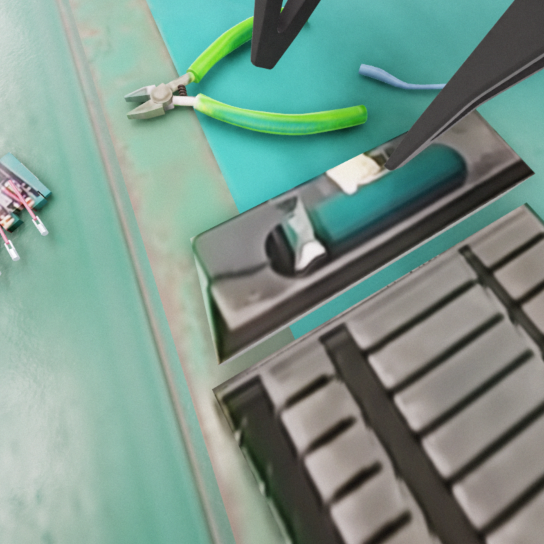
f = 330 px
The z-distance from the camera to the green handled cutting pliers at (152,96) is 157 millimeters.
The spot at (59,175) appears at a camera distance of 172 millimeters.
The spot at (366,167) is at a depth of 134 millimeters.
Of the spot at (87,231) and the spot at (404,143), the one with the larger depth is the spot at (87,231).
